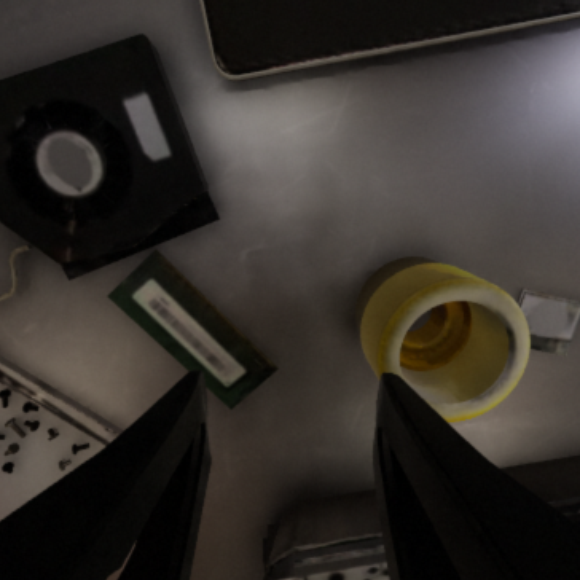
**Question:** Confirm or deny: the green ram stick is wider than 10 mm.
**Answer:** yep

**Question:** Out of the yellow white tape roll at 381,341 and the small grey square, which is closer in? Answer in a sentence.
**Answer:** That would be the yellow white tape roll.

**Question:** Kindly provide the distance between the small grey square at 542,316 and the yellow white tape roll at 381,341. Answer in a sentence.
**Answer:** It's about 87 mm.

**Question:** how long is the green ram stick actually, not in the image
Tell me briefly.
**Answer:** close to 68 mm

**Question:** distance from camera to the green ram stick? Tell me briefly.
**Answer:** Estimated at 152 mm.

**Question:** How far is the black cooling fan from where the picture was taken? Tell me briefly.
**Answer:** About 133 mm.

